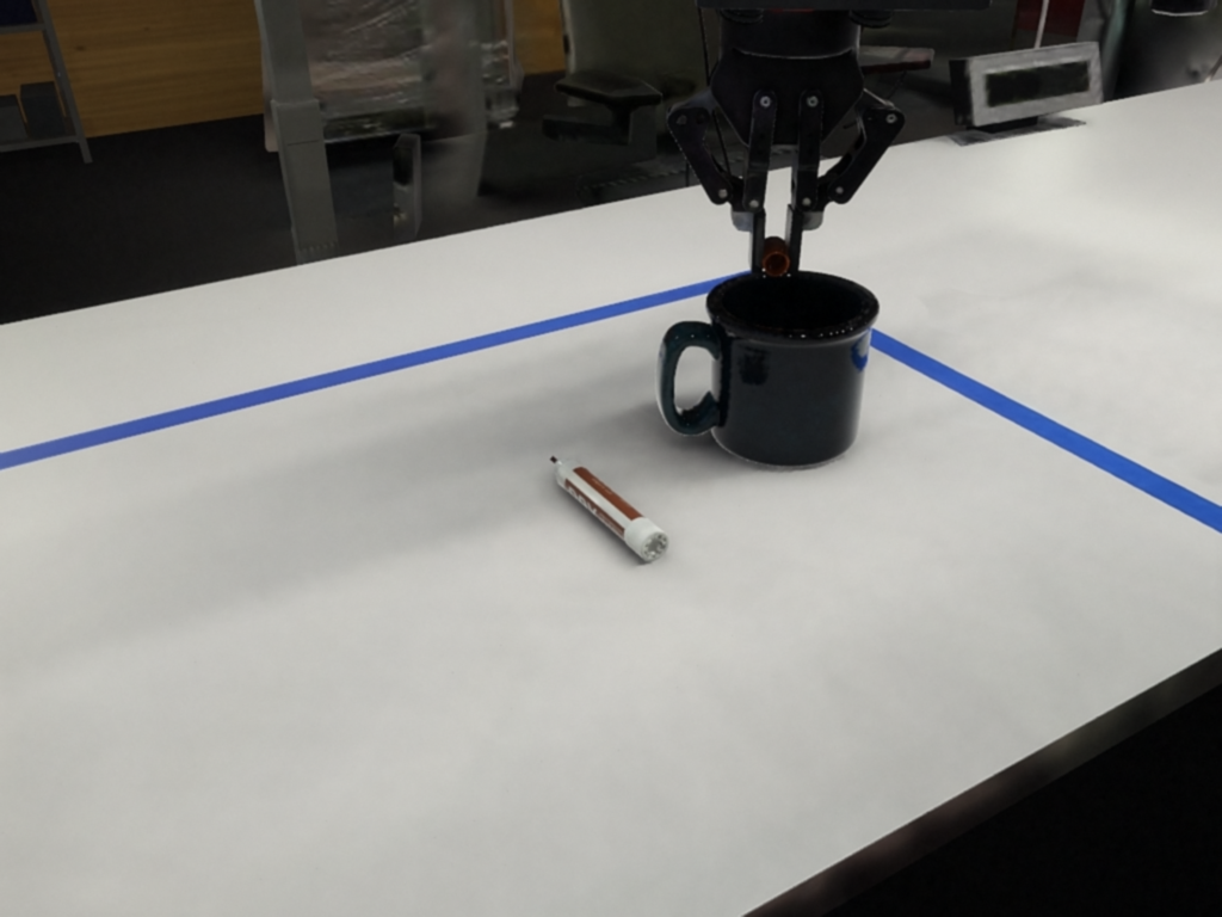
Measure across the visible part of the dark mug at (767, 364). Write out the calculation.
True size ≈ 12.5 cm
Edges: (660, 345), (864, 381)
Size in pixels = sqrt((864 - 660)^2 + (381 - 345)^2) = 207 px
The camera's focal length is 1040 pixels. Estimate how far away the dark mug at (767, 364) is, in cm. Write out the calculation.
Depth = focal length * true size / size in pixels = 1040 * 12.5 / 207 = 62.8 cm
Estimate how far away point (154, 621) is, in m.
0.53
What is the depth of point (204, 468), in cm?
65.7
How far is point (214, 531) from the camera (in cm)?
59.6
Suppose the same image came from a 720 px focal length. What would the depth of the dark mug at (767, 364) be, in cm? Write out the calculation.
Depth = focal length * true size / size in pixels = 720 * 12.5 / 207 = 43.5 cm
